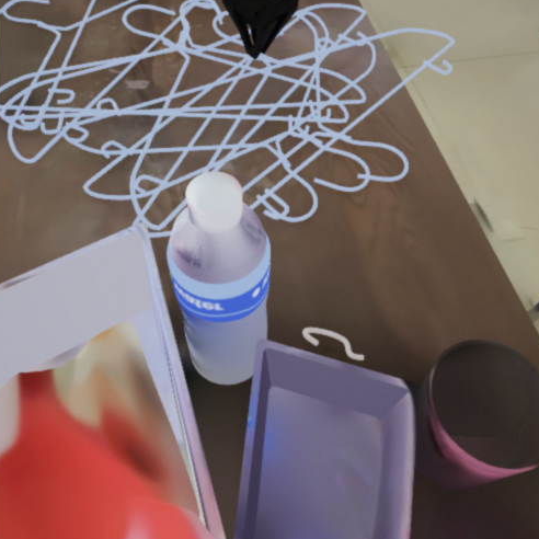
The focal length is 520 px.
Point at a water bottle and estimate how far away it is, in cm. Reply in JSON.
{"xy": [216, 272], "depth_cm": 31.0}
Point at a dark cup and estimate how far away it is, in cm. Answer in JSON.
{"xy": [488, 399], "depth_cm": 42.3}
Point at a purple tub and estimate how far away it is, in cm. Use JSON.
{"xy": [302, 415], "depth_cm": 43.1}
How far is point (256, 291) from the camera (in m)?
0.340
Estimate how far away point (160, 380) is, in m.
0.442
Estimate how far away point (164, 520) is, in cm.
27.0
